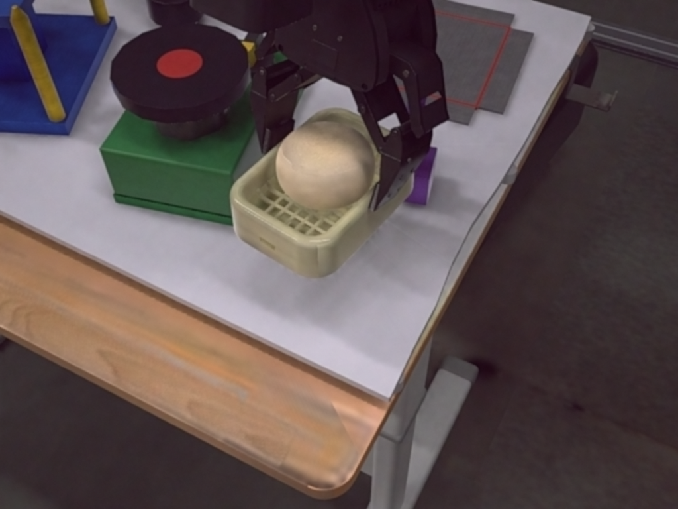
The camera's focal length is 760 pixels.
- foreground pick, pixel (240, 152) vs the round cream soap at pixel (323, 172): the round cream soap at pixel (323, 172)
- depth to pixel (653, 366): 1.222 m
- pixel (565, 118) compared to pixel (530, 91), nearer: pixel (530, 91)
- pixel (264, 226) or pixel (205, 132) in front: pixel (264, 226)
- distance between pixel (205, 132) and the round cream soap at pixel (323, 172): 0.152 m
